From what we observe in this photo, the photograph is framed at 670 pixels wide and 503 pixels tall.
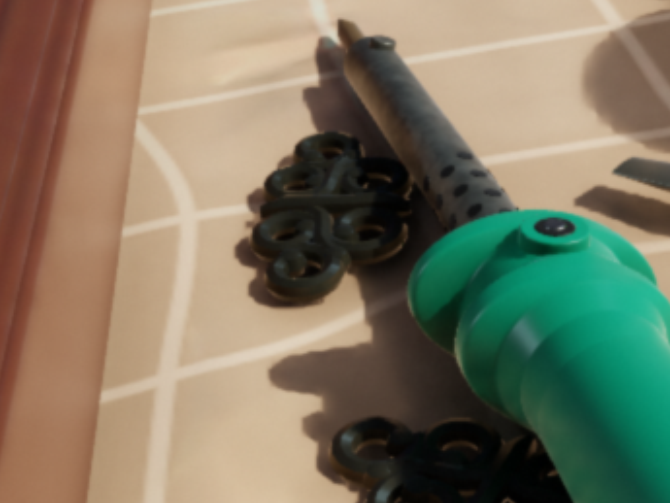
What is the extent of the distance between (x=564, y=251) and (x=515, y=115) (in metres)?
0.08

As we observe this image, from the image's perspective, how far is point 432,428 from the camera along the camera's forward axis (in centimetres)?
20.2

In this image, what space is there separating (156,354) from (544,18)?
0.12 m

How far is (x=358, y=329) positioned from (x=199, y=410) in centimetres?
2.7

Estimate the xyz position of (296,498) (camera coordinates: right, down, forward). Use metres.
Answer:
(-0.005, 0.030, 0.197)

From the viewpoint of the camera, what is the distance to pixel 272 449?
8.08 inches

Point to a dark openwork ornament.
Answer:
(305, 218)

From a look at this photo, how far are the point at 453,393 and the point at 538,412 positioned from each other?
3.2 centimetres

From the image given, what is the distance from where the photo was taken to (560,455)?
17.5 cm

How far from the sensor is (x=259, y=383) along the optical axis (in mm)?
218

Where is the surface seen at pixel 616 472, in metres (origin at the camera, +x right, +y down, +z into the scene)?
(0.028, 0.022, 0.163)

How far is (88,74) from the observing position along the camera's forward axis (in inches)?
9.44

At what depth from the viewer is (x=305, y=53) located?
302 millimetres

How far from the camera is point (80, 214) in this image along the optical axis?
0.22 meters

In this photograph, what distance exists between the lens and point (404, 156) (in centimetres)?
24.8

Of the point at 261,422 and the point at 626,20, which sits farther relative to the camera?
the point at 626,20
